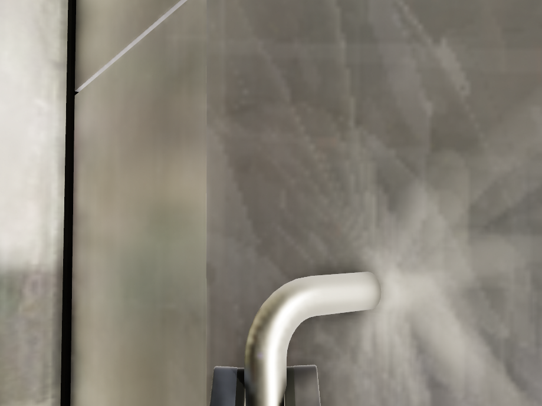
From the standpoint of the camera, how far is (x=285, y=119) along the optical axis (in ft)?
0.50

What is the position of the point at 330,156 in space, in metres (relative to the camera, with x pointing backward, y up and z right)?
(-0.137, 0.011, 0.014)

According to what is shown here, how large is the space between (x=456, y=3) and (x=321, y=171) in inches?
1.95

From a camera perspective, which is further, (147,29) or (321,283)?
(147,29)

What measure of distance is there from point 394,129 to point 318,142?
0.03 meters

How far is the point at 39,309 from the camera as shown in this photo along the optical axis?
2.419ft

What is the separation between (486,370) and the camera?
9.9 centimetres

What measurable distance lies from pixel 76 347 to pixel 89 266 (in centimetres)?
11.6

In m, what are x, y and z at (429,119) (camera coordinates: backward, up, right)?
(-0.111, 0.016, 0.030)

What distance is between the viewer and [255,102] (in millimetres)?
167

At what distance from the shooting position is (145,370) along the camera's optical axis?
0.51 m

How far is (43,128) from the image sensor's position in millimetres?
749

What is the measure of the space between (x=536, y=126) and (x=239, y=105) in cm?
9.9

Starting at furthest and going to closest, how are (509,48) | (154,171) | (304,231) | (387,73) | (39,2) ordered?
(39,2)
(154,171)
(304,231)
(387,73)
(509,48)

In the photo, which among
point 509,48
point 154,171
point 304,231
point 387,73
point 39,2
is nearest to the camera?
point 509,48

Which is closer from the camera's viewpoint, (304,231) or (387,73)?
(387,73)

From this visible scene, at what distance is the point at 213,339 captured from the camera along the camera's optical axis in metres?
0.19

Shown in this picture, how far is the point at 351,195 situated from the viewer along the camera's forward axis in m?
0.13

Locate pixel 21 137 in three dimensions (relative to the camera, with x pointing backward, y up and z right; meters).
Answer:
(-0.735, 0.083, -0.315)

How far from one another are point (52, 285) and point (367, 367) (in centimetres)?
69.5

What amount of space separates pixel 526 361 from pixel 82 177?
2.226 ft

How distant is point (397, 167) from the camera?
118 mm
